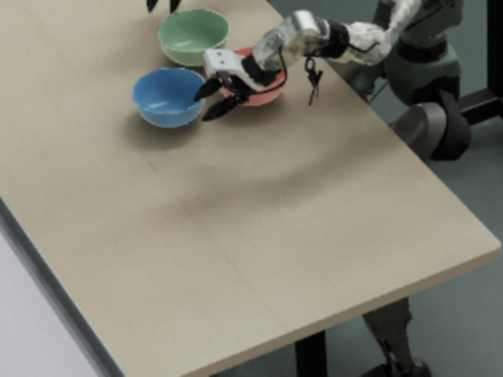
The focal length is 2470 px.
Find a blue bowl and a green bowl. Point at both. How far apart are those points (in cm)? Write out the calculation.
Blue bowl: pixel (161, 103), depth ≈ 440.1 cm
Green bowl: pixel (191, 38), depth ≈ 454.1 cm
Gap across the image ≈ 13.2 cm
Depth gap = 454.1 − 440.1 = 14.0 cm
Total distance = √(gap across the image² + depth gap²) = √(13.2² + 14.0²) = 19.2 cm
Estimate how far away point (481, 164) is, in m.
5.385
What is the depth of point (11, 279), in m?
2.815
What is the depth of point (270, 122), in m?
4.340
